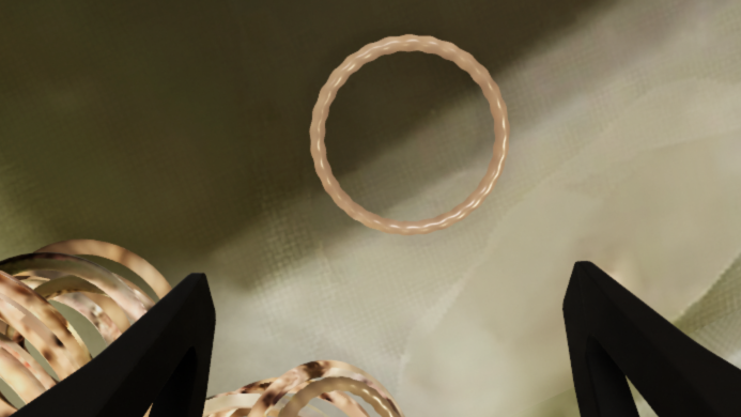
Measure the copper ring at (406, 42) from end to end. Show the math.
True size: about 5.5 cm
Edge pixels: (410, 34), (410, 234)
Size in the image = 234 - 34 = 200 px
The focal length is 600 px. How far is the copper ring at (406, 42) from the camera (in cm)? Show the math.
Depth = focal length * true size / size in the image = 600 * 5.5 / 200 = 16.5 cm
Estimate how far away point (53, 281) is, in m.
0.16
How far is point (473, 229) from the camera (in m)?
0.18
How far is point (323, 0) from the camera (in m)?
0.16
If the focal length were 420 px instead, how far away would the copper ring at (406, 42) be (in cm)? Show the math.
Depth = focal length * true size / size in the image = 420 * 5.5 / 200 = 11.6 cm
